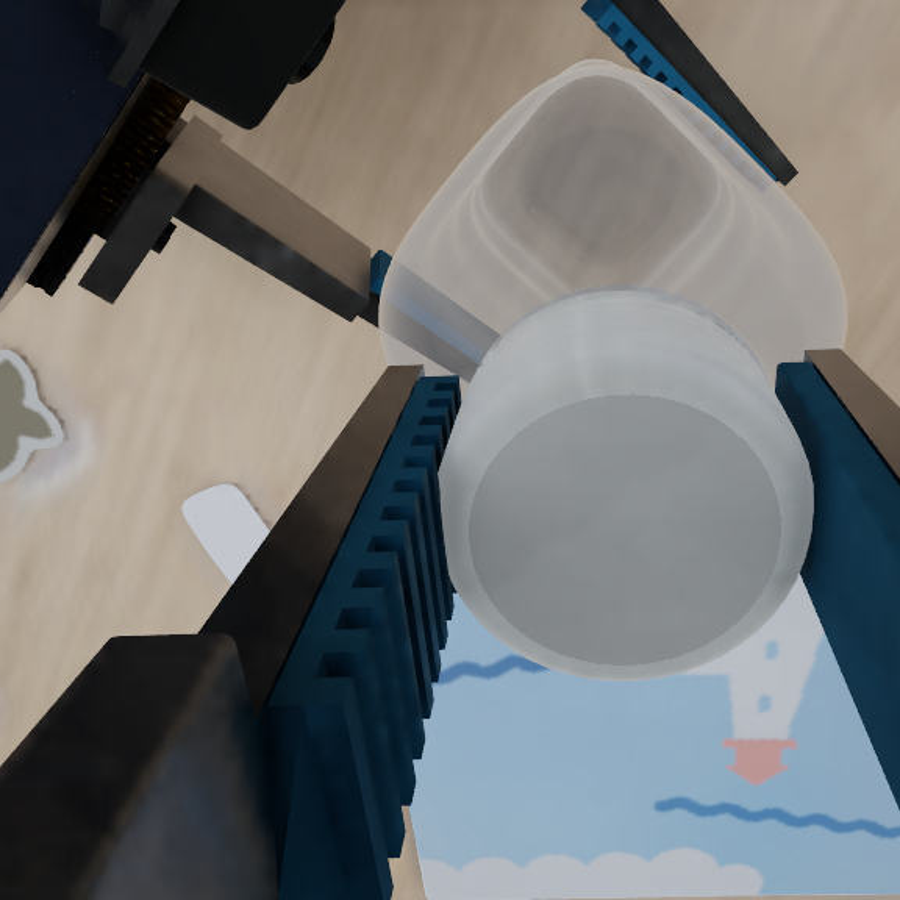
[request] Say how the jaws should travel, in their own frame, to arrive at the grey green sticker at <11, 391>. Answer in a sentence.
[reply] The gripper should go 0.206 m left, 0.076 m down and 0.203 m forward.
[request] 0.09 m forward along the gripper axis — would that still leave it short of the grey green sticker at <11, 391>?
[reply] Yes.
